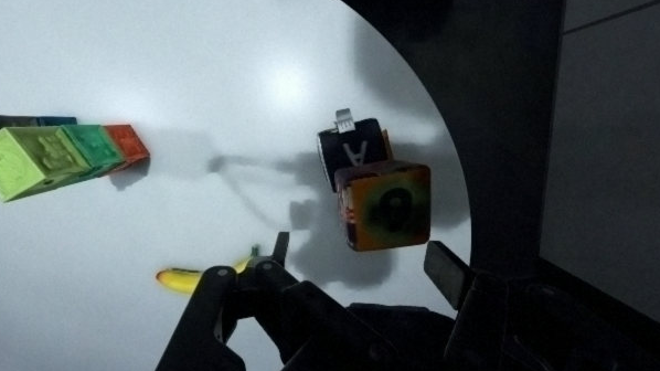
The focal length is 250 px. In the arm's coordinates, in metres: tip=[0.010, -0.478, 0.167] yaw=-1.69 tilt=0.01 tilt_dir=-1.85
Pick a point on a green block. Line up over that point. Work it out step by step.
Green block: pixel (98, 157)
Spot straight below the gripper: (330, 184)
Error right in the picture: about -0.281 m
Error up in the picture: about 0.020 m
Picture right, in the arm's axes = (cos(yaw), sin(yaw)) = (cos(-1.69), sin(-1.69)) = (-0.119, -0.993)
Picture up, in the arm's axes = (-sin(yaw), cos(yaw)) = (0.993, -0.119)
Move = error right * picture right + error up * picture up = -0.281 * (-0.119, -0.993) + 0.020 * (0.993, -0.119) = (0.053, 0.277) m
New position = tip + move = (0.010, -0.478) + (0.053, 0.277) = (0.063, -0.201) m
Distance to move = sqrt(0.053^2 + 0.277^2) = 0.282 m
Lined up before the move (within 0.02 m)? 0.282 >= 0.02, so no
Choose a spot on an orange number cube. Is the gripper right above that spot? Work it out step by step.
Orange number cube: pixel (398, 215)
Spot straight below the gripper: (330, 184)
Error right in the picture: about 0.057 m
Error up in the picture: about -0.006 m
Picture right, in the arm's axes = (cos(yaw), sin(yaw)) = (cos(-1.69), sin(-1.69)) = (-0.119, -0.993)
Picture up, in the arm's axes = (-sin(yaw), cos(yaw)) = (0.993, -0.119)
Move = error right * picture right + error up * picture up = 0.057 * (-0.119, -0.993) + (-0.006) * (0.993, -0.119) = (-0.013, -0.056) m
New position = tip + move = (0.010, -0.478) + (-0.013, -0.056) = (-0.003, -0.534) m
Distance to move = sqrt((-0.013)^2 + (-0.056)^2) = 0.057 m
Lined up (within 0.02 m)? 0.057 >= 0.02, so no
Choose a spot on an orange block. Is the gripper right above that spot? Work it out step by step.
Orange block: pixel (134, 156)
Spot straight below the gripper: (330, 184)
Error right in the picture: about -0.277 m
Error up in the picture: about 0.014 m
Picture right, in the arm's axes = (cos(yaw), sin(yaw)) = (cos(-1.69), sin(-1.69)) = (-0.119, -0.993)
Picture up, in the arm's axes = (-sin(yaw), cos(yaw)) = (0.993, -0.119)
Move = error right * picture right + error up * picture up = -0.277 * (-0.119, -0.993) + 0.014 * (0.993, -0.119) = (0.047, 0.273) m
New position = tip + move = (0.010, -0.478) + (0.047, 0.273) = (0.057, -0.205) m
Distance to move = sqrt(0.047^2 + 0.273^2) = 0.277 m
Lined up (within 0.02 m)? 0.277 >= 0.02, so no
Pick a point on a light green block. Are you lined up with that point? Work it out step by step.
Light green block: pixel (28, 160)
Spot straight below the gripper: (330, 184)
Error right in the picture: about -0.288 m
Error up in the picture: about 0.026 m
Picture right, in the arm's axes = (cos(yaw), sin(yaw)) = (cos(-1.69), sin(-1.69)) = (-0.119, -0.993)
Picture up, in the arm's axes = (-sin(yaw), cos(yaw)) = (0.993, -0.119)
Move = error right * picture right + error up * picture up = -0.288 * (-0.119, -0.993) + 0.026 * (0.993, -0.119) = (0.060, 0.283) m
New position = tip + move = (0.010, -0.478) + (0.060, 0.283) = (0.070, -0.195) m
Distance to move = sqrt(0.060^2 + 0.283^2) = 0.289 m
Lined up (within 0.02 m)? 0.289 >= 0.02, so no
